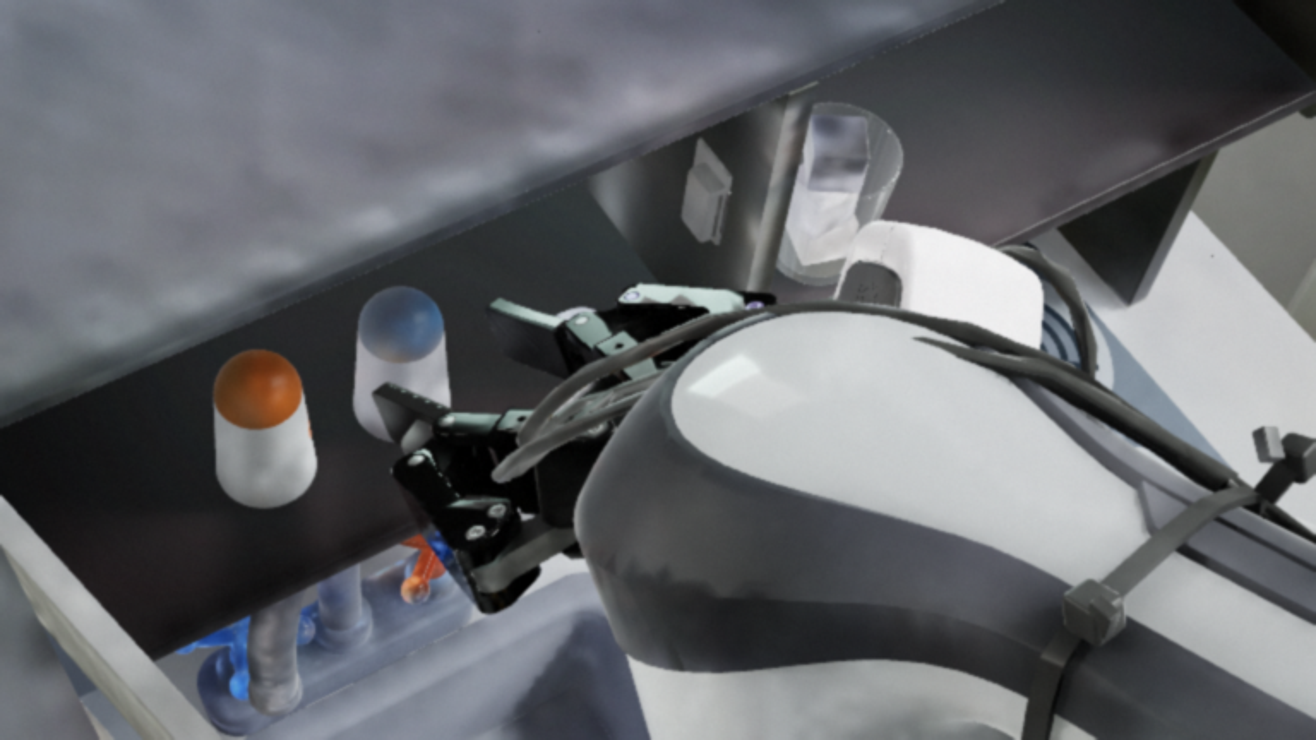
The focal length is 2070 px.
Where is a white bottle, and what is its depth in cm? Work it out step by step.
Pixel: (273, 446)
Edges: (214, 430), (310, 426)
Span in the image = √((310 - 214)² + (430 - 426)²) = 96 px
True span ≈ 3.2 cm
Depth = focal length · true span / span in the image = 2070 · 3.2 / 96 = 69.0 cm
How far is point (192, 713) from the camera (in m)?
0.513
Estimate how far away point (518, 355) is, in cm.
70.7
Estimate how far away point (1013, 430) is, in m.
0.381
